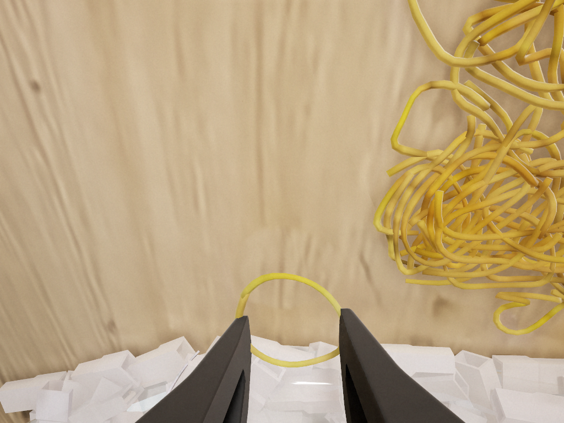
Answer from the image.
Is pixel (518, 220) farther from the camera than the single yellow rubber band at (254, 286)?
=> Yes
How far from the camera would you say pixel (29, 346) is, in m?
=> Around 0.163 metres
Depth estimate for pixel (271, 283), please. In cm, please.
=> Around 14.1 centimetres
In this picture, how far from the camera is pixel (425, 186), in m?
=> Around 0.115 metres
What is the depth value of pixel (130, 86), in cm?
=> Around 10.9 centimetres
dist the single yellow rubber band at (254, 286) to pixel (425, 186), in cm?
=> Around 5.9 centimetres
